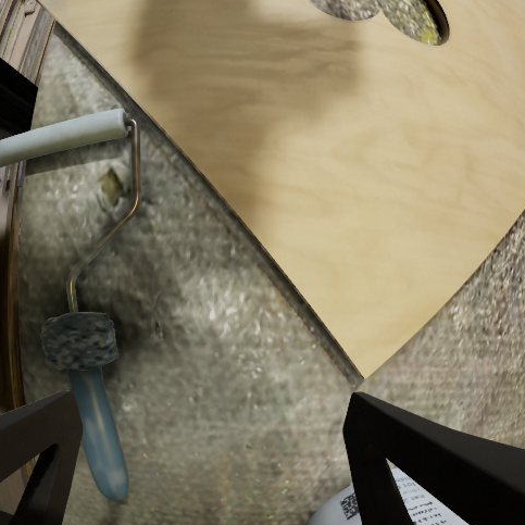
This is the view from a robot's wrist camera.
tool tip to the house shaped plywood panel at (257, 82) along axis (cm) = 15.5
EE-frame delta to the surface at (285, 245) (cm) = 4.2 to the right; 1.6 up; 13.4 forward
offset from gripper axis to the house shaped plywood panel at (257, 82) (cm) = 2.6 to the right; 12.0 up
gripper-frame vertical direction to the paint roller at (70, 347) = down
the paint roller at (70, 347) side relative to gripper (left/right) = left
